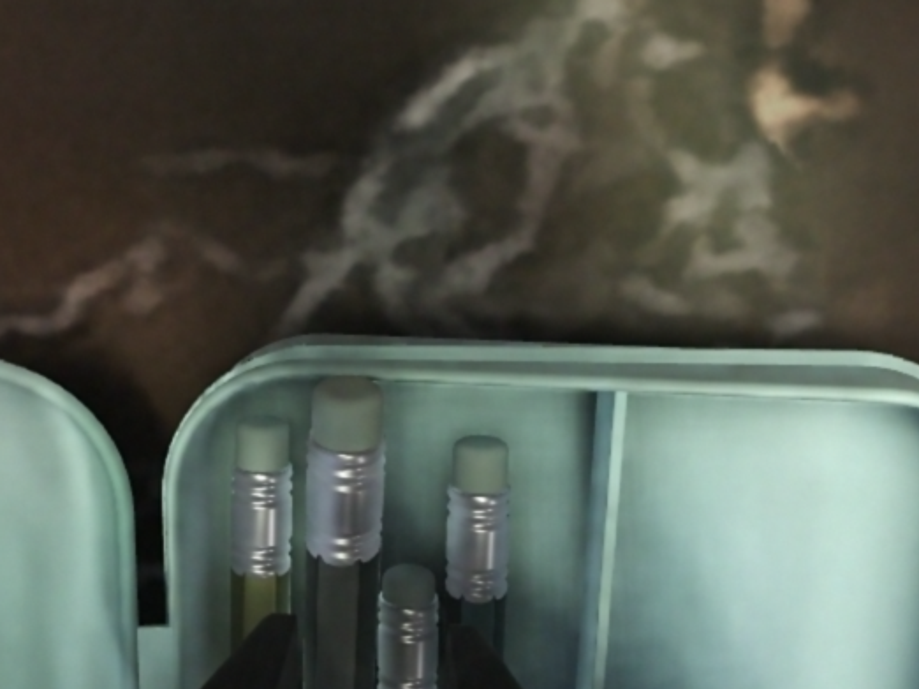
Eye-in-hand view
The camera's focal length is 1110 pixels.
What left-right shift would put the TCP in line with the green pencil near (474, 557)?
Right by 1.1 centimetres.
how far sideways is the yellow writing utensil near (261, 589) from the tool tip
Left by 1.4 centimetres.
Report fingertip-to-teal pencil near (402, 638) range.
1.8 centimetres.
